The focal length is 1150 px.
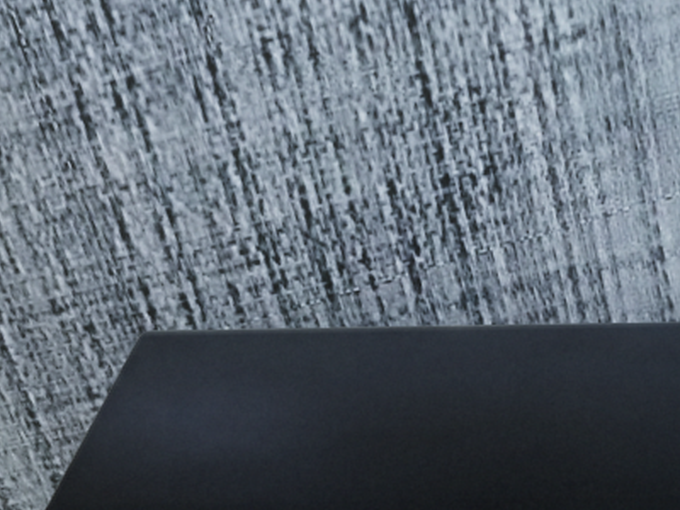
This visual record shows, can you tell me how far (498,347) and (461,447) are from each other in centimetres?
2.7

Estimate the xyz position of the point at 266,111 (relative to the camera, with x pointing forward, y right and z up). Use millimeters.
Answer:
(183, -11, 22)

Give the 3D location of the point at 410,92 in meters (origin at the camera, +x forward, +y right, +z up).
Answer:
(0.181, 0.011, 0.025)

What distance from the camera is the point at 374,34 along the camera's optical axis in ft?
0.58

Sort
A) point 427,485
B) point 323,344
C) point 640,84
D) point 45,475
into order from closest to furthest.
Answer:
point 427,485
point 323,344
point 640,84
point 45,475

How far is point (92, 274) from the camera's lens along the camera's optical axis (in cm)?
19.5

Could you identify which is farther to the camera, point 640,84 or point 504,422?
point 640,84

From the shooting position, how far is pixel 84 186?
19.0 centimetres

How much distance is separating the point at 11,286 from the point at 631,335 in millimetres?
107

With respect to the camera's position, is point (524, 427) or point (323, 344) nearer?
point (524, 427)

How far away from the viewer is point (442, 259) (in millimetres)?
189

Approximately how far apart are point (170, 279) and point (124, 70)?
35 mm

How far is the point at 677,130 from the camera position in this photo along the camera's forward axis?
178 millimetres

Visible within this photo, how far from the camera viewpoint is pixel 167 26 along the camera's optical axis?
181 mm

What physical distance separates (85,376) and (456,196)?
0.07 metres

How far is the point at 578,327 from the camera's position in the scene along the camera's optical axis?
0.479 ft

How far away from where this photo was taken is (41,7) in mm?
181

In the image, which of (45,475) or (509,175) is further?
(45,475)

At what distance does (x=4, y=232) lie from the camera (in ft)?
0.64

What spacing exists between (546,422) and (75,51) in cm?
10.0

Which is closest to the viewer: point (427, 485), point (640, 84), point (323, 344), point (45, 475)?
point (427, 485)

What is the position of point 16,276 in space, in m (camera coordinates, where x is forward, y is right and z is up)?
(0.197, -0.054, -0.004)
